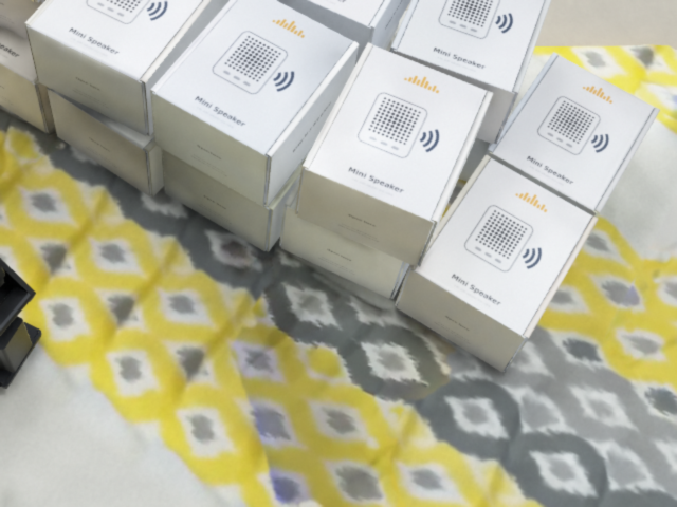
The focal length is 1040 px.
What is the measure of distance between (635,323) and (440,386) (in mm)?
223

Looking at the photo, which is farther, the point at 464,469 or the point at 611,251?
the point at 611,251

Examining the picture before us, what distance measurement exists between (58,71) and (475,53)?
1.318ft

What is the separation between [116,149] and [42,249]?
0.412ft

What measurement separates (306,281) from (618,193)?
36.9 cm

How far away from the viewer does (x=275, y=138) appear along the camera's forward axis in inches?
36.56

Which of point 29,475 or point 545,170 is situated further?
point 545,170

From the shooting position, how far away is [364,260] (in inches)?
40.01

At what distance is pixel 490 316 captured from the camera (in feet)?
3.17

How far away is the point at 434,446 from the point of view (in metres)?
0.99

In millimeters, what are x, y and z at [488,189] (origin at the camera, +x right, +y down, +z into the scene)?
(149, -64, 1032)

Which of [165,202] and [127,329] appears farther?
[165,202]

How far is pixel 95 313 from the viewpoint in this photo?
1.02m

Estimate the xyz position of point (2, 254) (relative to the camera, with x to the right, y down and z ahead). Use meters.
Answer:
(-0.335, 0.001, 1.035)

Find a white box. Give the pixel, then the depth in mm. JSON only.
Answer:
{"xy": [394, 138], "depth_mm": 943}

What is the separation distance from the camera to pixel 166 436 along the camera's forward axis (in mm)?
965

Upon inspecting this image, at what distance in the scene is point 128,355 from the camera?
39.33 inches

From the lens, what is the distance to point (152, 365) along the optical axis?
99.7cm
